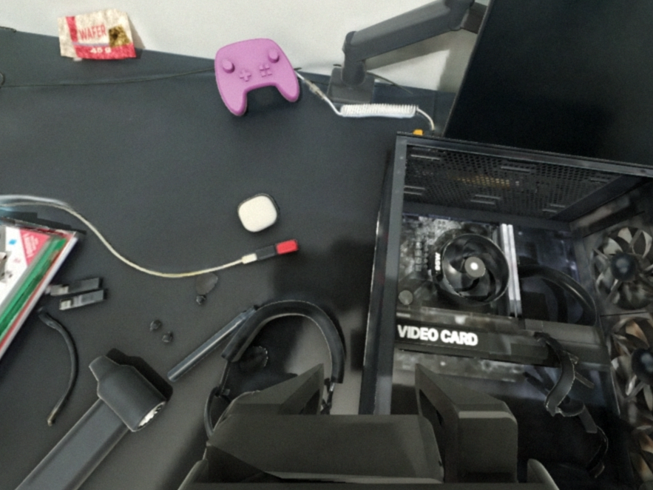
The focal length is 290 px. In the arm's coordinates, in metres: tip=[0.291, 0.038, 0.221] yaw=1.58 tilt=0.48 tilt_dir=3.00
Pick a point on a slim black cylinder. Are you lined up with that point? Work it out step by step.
Slim black cylinder: at (174, 371)
Spot straight below the gripper: (355, 352)
Offset right in the picture ~ -0.237 m
Offset up in the picture ~ -0.022 m
Picture right, in the arm's axes = (cos(yaw), sin(yaw)) = (cos(1.58), sin(1.58)) = (-0.009, 1.000)
Picture up, in the arm's axes = (-sin(yaw), cos(yaw)) = (-1.000, -0.009)
Move = offset right * picture right + offset up * picture up = -0.237 * (-0.009, 1.000) + (-0.022) * (-1.000, -0.009) = (0.024, -0.237) m
New position = tip + move = (0.291, 0.038) + (0.024, -0.237) = (0.315, -0.199) m
Length of the move = sqrt(0.024**2 + (-0.237)**2) = 0.238 m
Lined up (within 0.02 m)? 0.238 >= 0.02, so no
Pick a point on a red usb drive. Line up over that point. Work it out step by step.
Red usb drive: at (280, 250)
Spot straight below the gripper: (355, 352)
Offset right in the picture ~ -0.123 m
Offset up in the picture ~ 0.146 m
Picture right, in the arm's axes = (cos(yaw), sin(yaw)) = (cos(1.58), sin(1.58)) = (-0.009, 1.000)
Picture up, in the arm's axes = (-sin(yaw), cos(yaw)) = (-1.000, -0.009)
Move = offset right * picture right + offset up * picture up = -0.123 * (-0.009, 1.000) + 0.146 * (-1.000, -0.009) = (-0.145, -0.124) m
New position = tip + move = (0.291, 0.038) + (-0.145, -0.124) = (0.146, -0.086) m
Length of the move = sqrt((-0.145)**2 + (-0.124)**2) = 0.191 m
Already lined up (within 0.02 m)? 0.191 >= 0.02, so no
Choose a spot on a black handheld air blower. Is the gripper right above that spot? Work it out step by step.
Black handheld air blower: at (121, 383)
Spot straight below the gripper: (355, 352)
Offset right in the picture ~ -0.284 m
Offset up in the picture ~ -0.032 m
Picture right, in the arm's axes = (cos(yaw), sin(yaw)) = (cos(1.58), sin(1.58)) = (-0.009, 1.000)
Picture up, in the arm's axes = (-sin(yaw), cos(yaw)) = (-1.000, -0.009)
Move = offset right * picture right + offset up * picture up = -0.284 * (-0.009, 1.000) + (-0.032) * (-1.000, -0.009) = (0.035, -0.284) m
New position = tip + move = (0.291, 0.038) + (0.035, -0.284) = (0.326, -0.246) m
Length of the move = sqrt(0.035**2 + (-0.284)**2) = 0.286 m
Lined up (within 0.02 m)? 0.286 >= 0.02, so no
